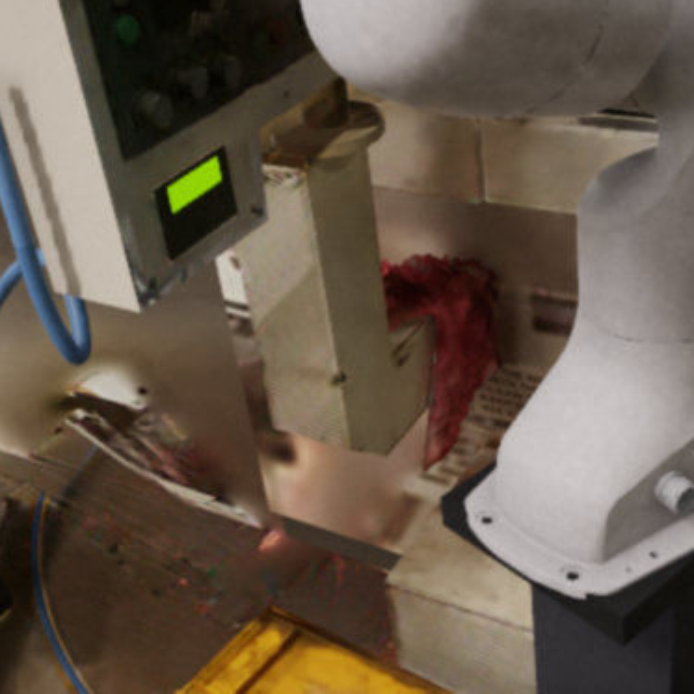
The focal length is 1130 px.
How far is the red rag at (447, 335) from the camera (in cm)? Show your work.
Physical size ≈ 20.7 cm
Opposite edges: (438, 258), (459, 433)
Size in pixels = √((459 − 438)² + (433 − 258)²) = 176 px
Depth = focal length × physical size ÷ size in pixels = 1130 × 20.7 ÷ 176 = 132.9 cm
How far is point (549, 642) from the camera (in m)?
0.944
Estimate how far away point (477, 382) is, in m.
1.366
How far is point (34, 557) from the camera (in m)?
1.899
